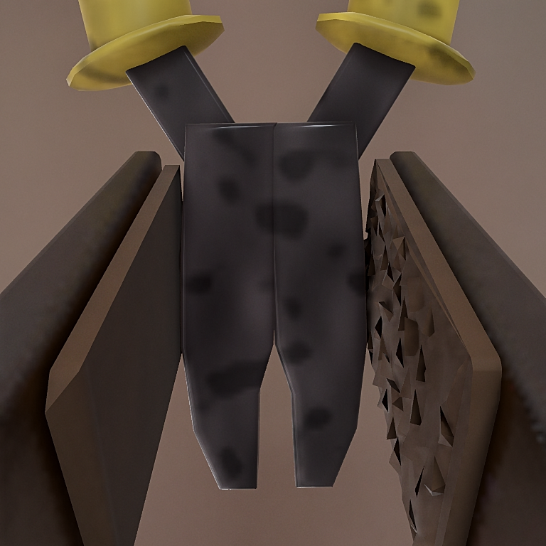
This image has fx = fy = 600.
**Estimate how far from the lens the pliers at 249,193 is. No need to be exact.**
around 8 cm

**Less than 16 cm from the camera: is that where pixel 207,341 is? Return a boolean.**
true

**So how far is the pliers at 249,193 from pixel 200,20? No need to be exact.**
around 2 cm

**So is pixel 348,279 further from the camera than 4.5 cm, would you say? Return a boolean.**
true

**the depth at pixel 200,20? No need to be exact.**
around 7 cm

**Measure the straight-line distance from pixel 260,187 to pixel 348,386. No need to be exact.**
around 3 cm

